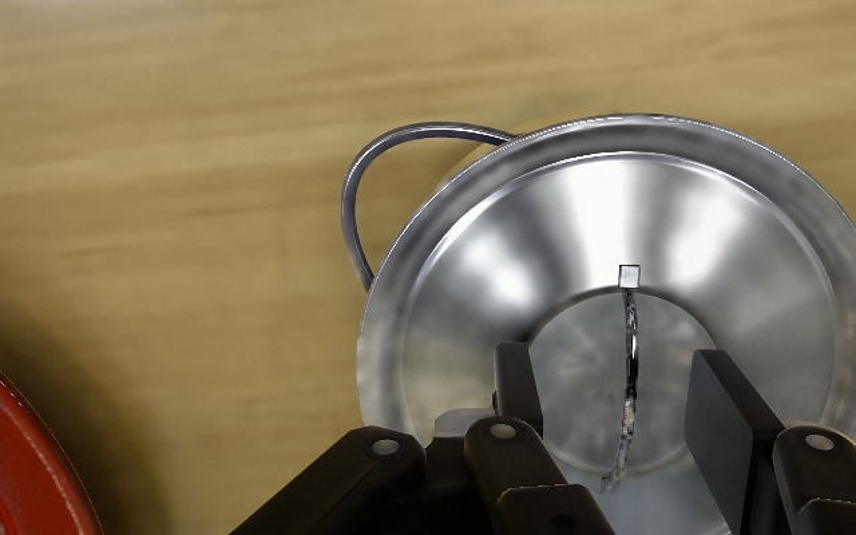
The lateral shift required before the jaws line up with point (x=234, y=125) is 99 mm left.
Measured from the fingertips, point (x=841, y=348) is 58 mm away.
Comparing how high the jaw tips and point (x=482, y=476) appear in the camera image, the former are higher.
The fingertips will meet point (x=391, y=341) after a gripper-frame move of 48 mm left, 3 mm up and 15 mm forward.
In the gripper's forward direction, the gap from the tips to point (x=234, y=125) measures 70 mm.
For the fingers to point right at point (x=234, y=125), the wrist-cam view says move up.
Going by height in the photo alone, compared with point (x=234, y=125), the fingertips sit lower.
